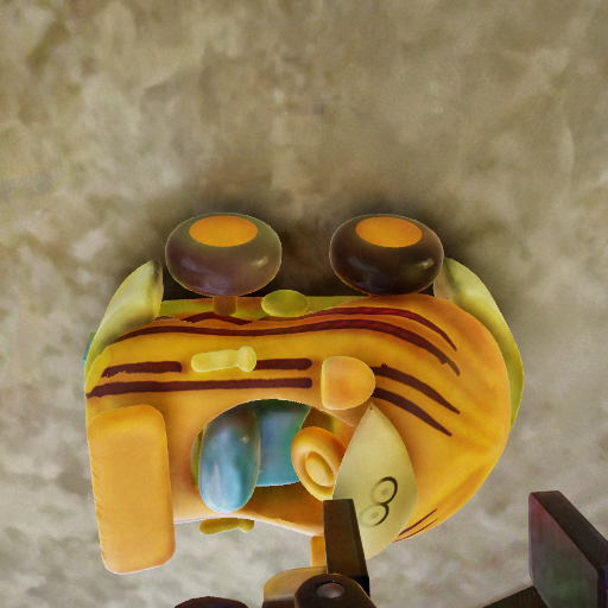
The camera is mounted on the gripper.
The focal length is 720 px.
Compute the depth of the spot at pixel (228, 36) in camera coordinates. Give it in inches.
6.9 in
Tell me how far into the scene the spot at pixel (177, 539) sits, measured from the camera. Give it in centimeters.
27.3 cm
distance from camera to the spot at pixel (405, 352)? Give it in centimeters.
17.1 cm
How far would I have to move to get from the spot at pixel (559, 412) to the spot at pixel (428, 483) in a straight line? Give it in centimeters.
9.1 cm
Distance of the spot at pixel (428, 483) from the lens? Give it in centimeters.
18.2 cm
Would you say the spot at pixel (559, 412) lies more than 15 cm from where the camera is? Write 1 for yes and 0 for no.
1
